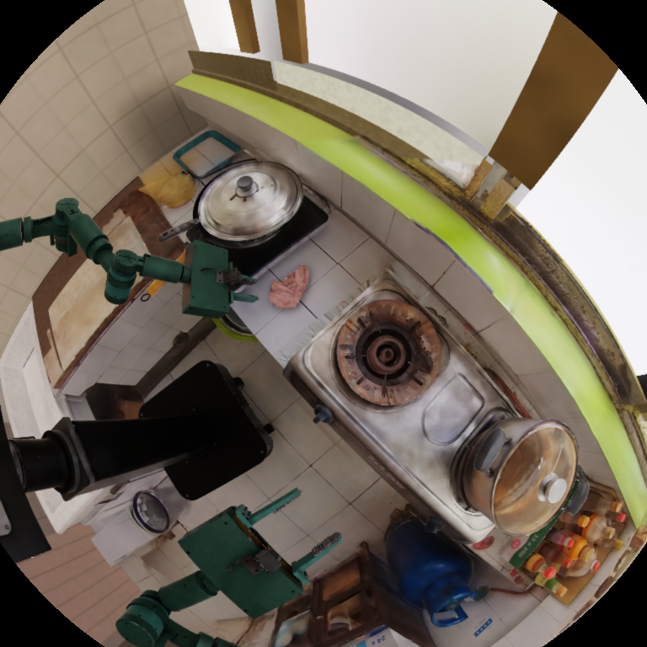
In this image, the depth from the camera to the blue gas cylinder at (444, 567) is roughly 25.0 inches.
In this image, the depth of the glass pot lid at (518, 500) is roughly 12.9 inches.
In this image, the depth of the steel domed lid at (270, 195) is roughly 24.1 inches.
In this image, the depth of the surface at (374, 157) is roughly 19.6 inches.
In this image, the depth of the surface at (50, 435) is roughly 12.1 inches.
